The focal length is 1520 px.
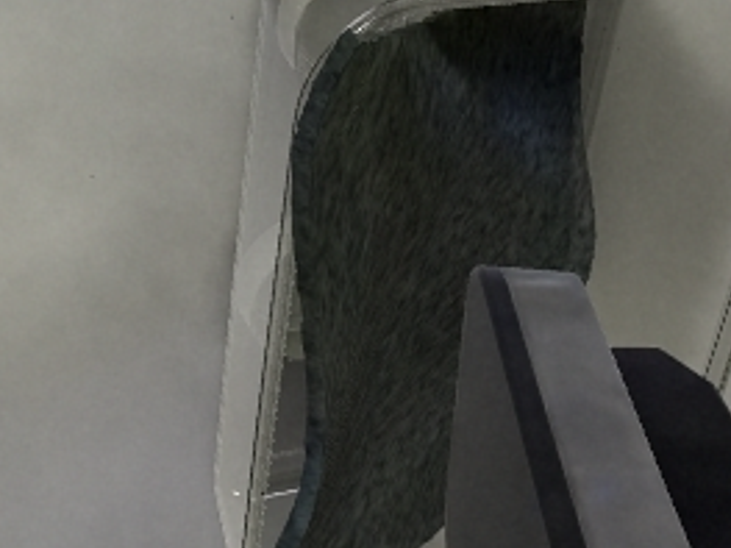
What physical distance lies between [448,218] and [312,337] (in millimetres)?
67

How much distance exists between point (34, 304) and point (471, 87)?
0.10m

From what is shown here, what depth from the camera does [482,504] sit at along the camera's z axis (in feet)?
0.28

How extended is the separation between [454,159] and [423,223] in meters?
0.01

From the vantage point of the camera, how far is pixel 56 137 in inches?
11.66

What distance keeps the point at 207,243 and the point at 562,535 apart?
0.26 m

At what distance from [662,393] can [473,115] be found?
212 millimetres

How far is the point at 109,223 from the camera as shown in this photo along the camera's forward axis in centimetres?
31.3

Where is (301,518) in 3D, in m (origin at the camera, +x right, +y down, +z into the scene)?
(-0.011, 0.041, 0.253)

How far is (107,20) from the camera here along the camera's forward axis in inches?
11.30

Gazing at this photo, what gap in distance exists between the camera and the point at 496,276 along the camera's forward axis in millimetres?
90

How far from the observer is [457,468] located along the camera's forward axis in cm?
9.7

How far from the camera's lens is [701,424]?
0.08 metres

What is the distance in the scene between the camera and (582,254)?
0.35 metres

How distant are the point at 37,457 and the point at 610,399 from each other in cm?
27.7

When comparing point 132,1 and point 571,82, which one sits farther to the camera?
point 571,82

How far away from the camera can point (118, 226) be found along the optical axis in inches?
12.37

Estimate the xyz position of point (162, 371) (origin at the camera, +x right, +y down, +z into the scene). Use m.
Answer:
(-0.046, 0.022, 0.341)

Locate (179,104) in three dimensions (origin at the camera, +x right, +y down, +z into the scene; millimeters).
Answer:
(-37, -34, 304)
